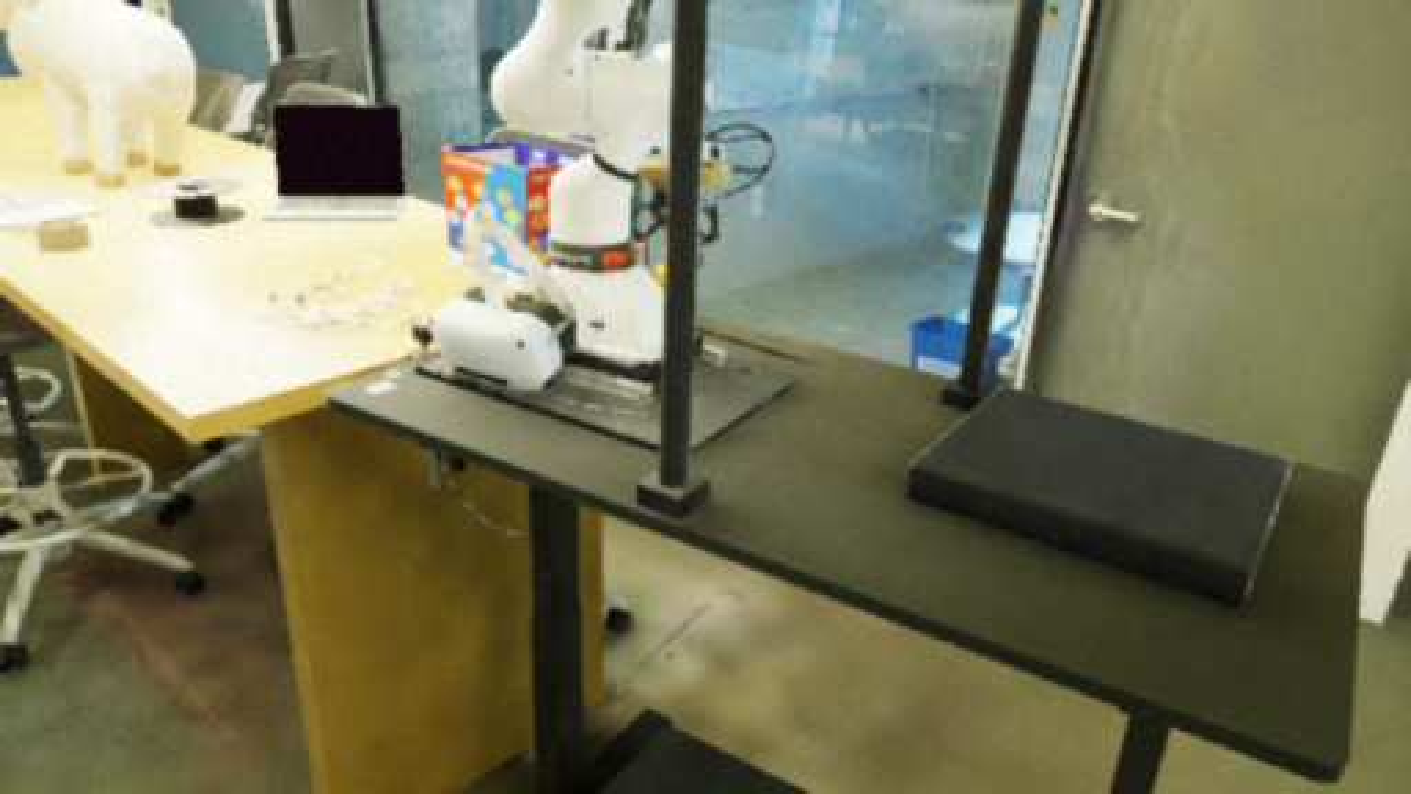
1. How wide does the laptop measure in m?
0.30 m
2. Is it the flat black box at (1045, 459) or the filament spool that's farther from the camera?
the filament spool
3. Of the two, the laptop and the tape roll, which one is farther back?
the laptop
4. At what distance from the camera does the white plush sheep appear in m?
2.38 m
